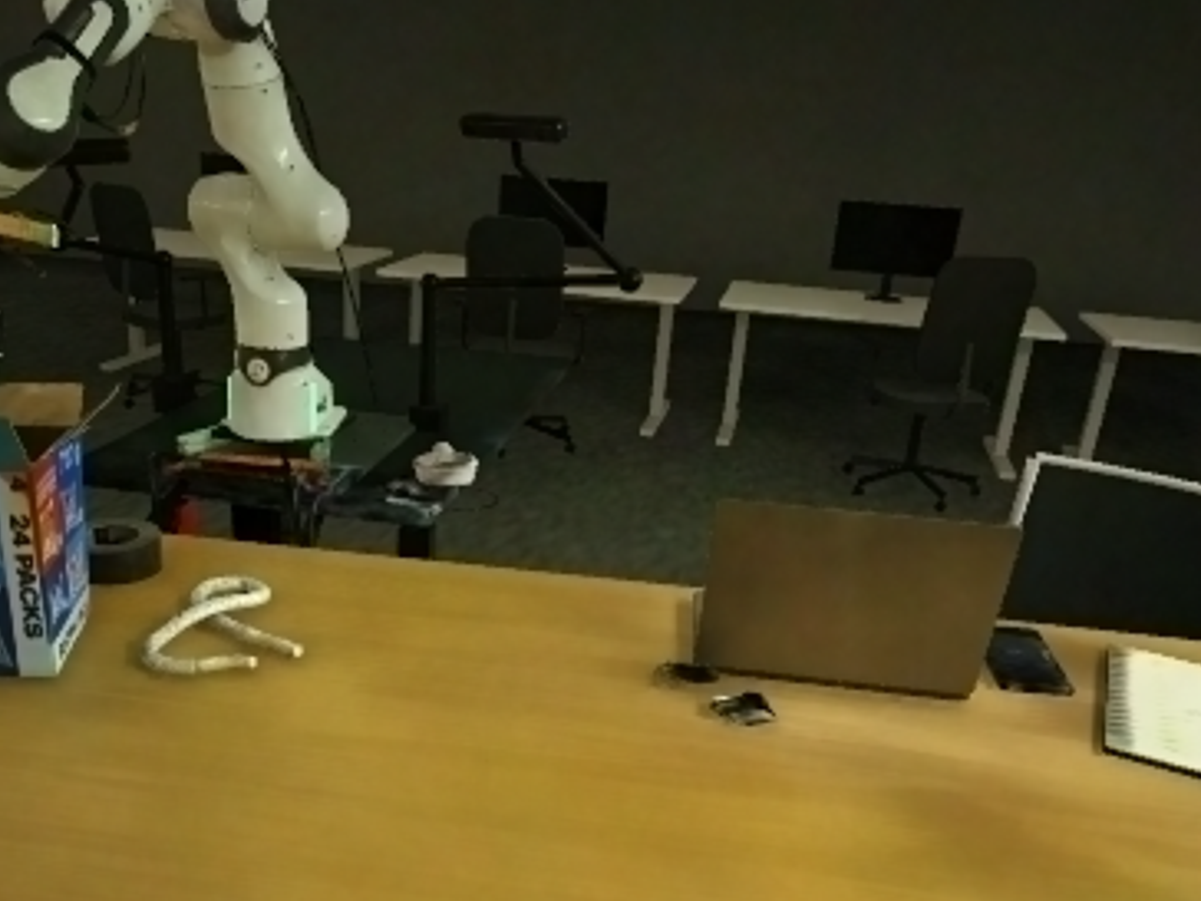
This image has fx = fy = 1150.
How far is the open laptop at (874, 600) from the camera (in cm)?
120.9
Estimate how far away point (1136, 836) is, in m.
1.07
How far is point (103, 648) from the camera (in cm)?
130.8
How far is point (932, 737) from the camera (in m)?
1.22
